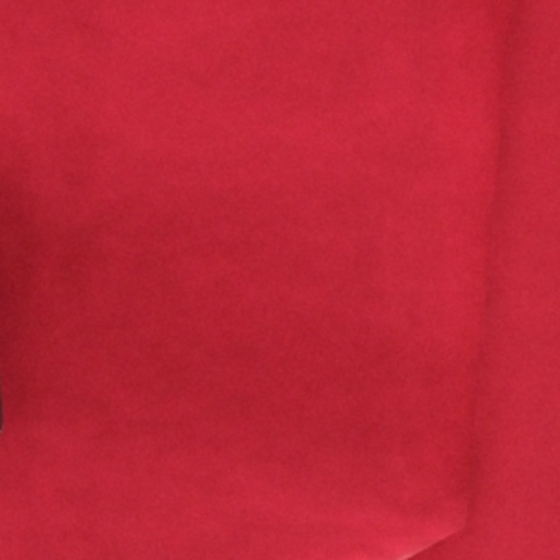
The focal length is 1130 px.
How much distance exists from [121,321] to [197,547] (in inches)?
0.86

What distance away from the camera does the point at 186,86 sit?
0.088 meters

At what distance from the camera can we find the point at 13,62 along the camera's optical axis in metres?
0.088

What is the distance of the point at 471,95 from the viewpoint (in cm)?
8.9

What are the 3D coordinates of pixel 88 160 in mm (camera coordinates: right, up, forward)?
(-15, 10, 90)

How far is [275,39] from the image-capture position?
3.37 inches

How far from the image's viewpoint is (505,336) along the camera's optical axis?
0.323 feet

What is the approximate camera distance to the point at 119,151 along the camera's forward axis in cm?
9.0

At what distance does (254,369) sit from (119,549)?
2.2 centimetres

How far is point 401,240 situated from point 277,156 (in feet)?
0.040

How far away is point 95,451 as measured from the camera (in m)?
0.097

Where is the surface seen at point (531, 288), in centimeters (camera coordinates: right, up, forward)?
(2.2, -0.1, 9.7)

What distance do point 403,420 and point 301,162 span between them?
2.3cm

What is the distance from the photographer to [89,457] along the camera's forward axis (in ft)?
0.318

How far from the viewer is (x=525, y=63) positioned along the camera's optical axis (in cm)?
9.1

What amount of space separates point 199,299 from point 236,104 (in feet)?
0.054

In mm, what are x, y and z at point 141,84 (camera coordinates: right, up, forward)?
(-11, 15, 88)

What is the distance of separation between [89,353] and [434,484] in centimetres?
3.2
